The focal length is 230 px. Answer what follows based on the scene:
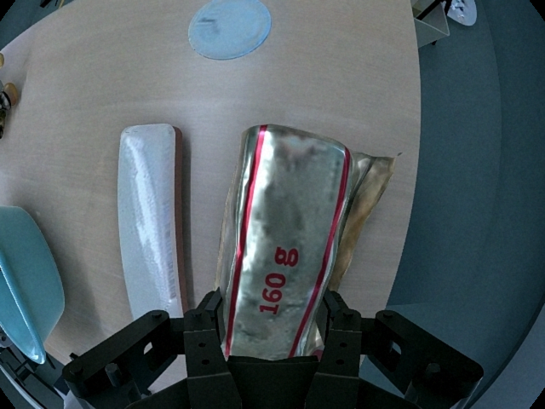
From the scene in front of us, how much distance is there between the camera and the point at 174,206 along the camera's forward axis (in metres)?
0.153

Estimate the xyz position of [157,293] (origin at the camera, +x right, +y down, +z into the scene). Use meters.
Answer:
(-0.094, 0.073, 0.159)

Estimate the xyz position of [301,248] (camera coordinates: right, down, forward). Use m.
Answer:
(0.012, 0.019, 0.095)

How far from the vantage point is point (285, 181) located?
0.091 meters

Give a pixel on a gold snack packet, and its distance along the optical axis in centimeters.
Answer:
(283, 245), 9.4 centimeters

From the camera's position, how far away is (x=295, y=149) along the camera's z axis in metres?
0.091

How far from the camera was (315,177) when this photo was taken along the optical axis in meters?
0.092

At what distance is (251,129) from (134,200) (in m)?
0.109

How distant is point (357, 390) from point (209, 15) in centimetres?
23.1

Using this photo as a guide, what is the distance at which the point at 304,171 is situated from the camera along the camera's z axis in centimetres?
9.2

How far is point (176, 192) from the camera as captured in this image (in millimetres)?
154

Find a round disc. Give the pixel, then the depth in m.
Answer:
(213,37), 0.138 m

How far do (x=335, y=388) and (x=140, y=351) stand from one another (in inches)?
2.78

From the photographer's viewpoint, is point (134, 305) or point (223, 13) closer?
point (223, 13)

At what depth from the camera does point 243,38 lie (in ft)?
0.454

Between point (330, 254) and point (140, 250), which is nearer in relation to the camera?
point (330, 254)

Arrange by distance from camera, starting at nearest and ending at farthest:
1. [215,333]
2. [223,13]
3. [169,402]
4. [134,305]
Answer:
1. [169,402]
2. [215,333]
3. [223,13]
4. [134,305]

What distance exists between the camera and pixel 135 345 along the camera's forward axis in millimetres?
62
